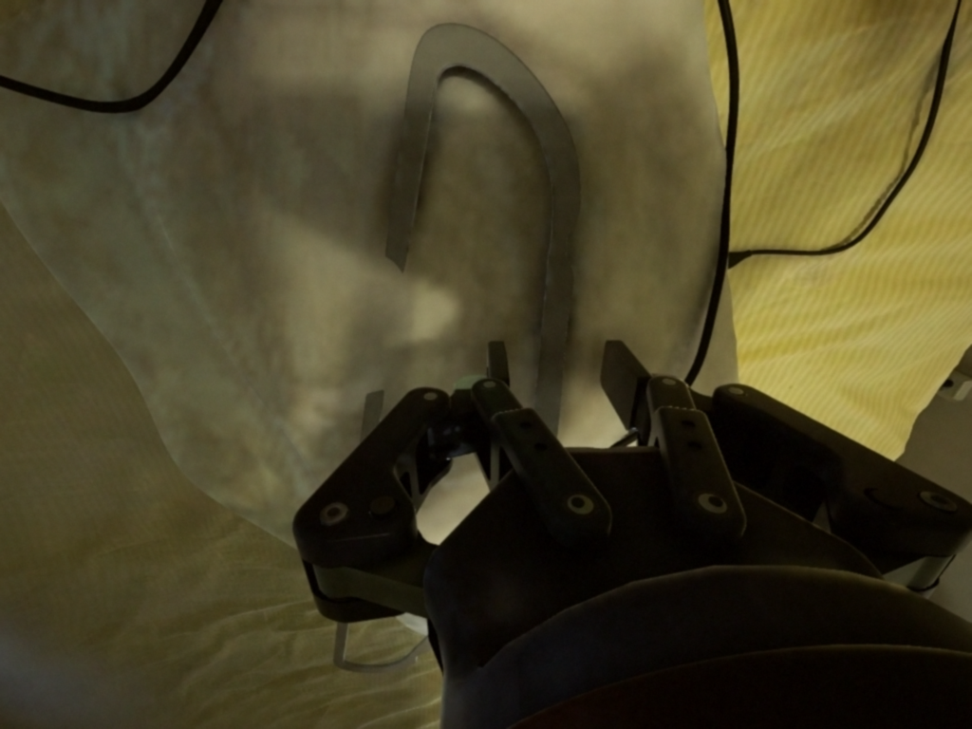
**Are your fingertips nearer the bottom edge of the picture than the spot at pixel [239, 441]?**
No

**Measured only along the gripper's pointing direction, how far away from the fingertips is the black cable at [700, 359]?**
Roughly 1.6 centimeters

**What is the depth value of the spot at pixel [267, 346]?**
Roughly 18.3 centimeters

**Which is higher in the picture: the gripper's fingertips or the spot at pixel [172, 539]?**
The gripper's fingertips

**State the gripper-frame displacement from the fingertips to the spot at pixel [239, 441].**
Left: 19.2 centimeters, down: 8.8 centimeters and forward: 6.1 centimeters

